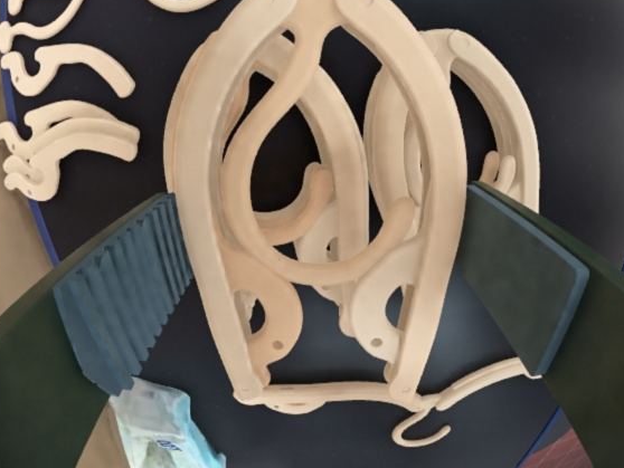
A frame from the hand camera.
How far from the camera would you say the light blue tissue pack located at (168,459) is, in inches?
7.1

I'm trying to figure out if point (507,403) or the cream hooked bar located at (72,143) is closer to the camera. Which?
cream hooked bar located at (72,143)

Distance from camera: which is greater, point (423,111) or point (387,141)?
point (387,141)

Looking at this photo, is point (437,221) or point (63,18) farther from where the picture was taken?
point (63,18)

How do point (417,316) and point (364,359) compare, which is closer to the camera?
point (417,316)

